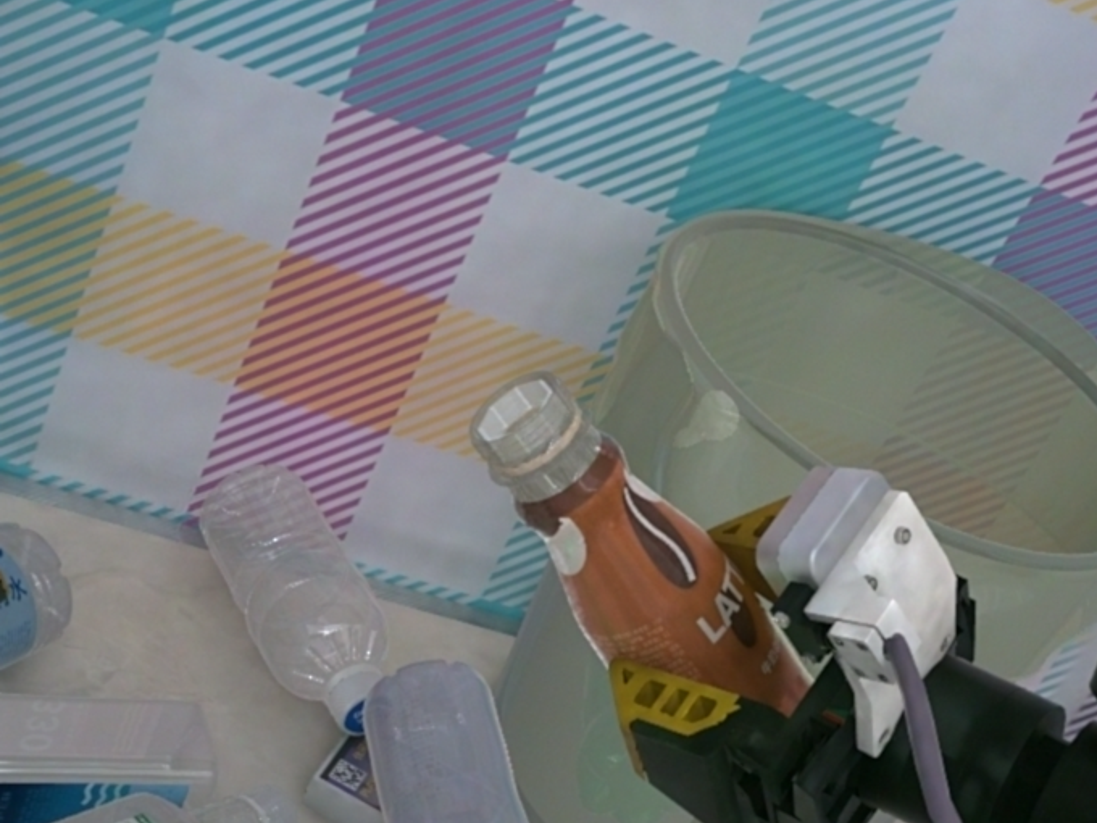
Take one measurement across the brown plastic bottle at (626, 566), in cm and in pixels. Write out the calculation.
True size ~ 5.1 cm
Endpoints: (573, 613), (686, 516)
Size in pixels = sqrt((686 - 573)**2 + (613 - 516)**2) = 149 px
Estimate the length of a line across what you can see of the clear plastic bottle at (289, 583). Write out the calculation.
True size ~ 6.0 cm
Endpoints: (242, 610), (345, 553)
Size in pixels = sqrt((345 - 242)**2 + (610 - 553)**2) = 118 px
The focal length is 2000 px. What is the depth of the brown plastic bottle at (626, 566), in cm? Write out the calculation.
Distance = focal length * true size / size in pixels = 2000 * 5.1 / 149 = 68.5 cm
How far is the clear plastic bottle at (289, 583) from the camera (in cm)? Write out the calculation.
Distance = focal length * true size / size in pixels = 2000 * 6.0 / 118 = 101.7 cm
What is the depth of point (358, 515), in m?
1.128
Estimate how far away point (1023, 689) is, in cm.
64.3
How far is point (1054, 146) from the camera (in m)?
1.021
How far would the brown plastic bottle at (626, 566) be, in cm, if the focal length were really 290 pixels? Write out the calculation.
Distance = focal length * true size / size in pixels = 290 * 5.1 / 149 = 9.9 cm
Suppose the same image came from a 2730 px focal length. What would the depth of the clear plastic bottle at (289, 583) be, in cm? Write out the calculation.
Distance = focal length * true size / size in pixels = 2730 * 6.0 / 118 = 138.8 cm
